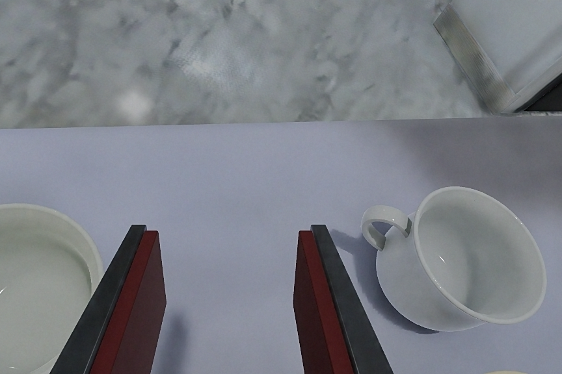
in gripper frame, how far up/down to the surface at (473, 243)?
down by 9.9 centimeters
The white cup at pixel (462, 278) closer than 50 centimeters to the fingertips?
yes
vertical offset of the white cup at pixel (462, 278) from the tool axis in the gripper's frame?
down by 12.6 centimeters
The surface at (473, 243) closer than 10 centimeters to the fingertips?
no
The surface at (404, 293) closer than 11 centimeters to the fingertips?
no
